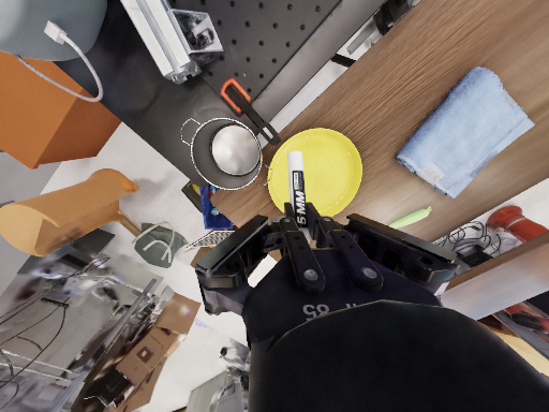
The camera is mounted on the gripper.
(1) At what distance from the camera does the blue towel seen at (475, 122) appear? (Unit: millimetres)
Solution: About 290mm
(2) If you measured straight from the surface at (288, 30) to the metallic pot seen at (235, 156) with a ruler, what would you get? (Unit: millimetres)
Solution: About 183mm
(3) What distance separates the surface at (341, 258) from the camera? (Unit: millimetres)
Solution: About 88mm
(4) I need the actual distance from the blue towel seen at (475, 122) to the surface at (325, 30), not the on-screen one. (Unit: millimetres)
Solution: About 301mm
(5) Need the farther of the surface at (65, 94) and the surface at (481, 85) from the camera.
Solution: The surface at (65, 94)
